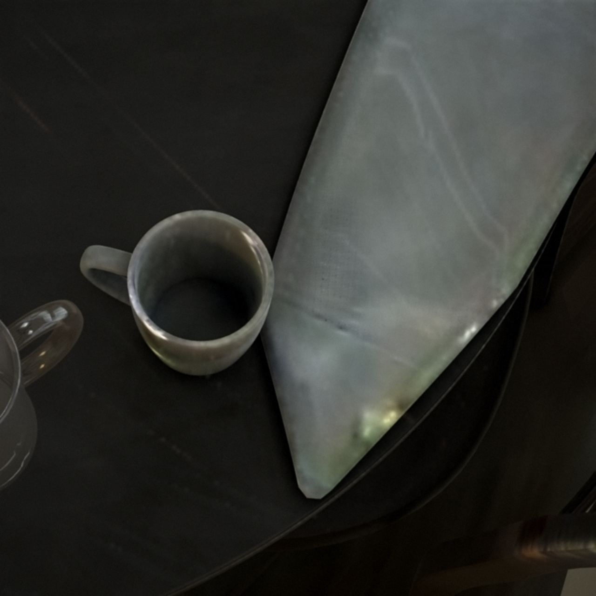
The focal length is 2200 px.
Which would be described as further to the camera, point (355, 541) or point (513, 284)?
point (355, 541)

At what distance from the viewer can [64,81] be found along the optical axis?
1506 millimetres

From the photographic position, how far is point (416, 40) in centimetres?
150.7

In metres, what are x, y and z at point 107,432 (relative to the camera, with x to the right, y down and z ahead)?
(-0.125, 0.088, 1.435)

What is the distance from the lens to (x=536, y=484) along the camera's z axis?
2.18 meters

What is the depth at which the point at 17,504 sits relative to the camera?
1418 millimetres

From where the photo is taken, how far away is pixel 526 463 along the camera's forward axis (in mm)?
2190

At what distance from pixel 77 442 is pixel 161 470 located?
0.189 ft

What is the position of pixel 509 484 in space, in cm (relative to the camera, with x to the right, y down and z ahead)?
(21.0, 18.5, 218.3)

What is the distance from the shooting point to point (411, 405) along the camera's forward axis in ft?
4.76

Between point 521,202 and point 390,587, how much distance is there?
0.76 m

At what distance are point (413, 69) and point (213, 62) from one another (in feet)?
0.45

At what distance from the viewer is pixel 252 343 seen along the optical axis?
1.46 metres

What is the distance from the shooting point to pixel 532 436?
7.212 ft

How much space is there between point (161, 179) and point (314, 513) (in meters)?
0.25

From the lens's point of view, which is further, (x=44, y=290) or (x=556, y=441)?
(x=556, y=441)

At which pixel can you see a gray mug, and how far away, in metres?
(194, 257), 1.430 metres
